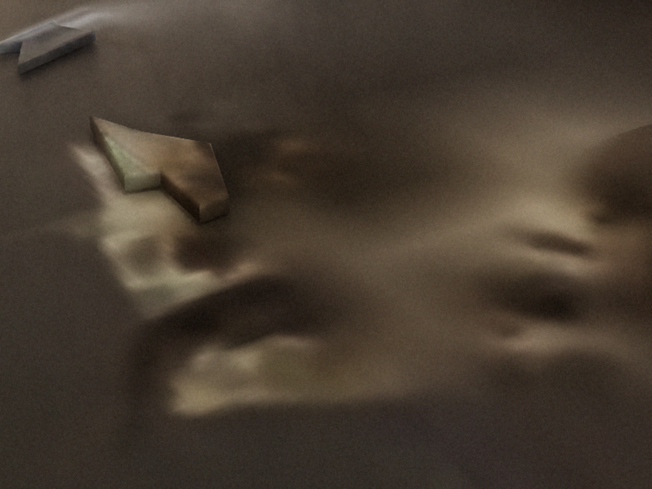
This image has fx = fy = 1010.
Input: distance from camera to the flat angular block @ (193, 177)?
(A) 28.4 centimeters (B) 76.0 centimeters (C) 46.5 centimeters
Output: A
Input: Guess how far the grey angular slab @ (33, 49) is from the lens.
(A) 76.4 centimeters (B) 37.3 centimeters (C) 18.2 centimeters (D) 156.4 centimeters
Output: B
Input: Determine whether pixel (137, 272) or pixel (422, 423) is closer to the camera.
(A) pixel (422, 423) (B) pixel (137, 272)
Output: A
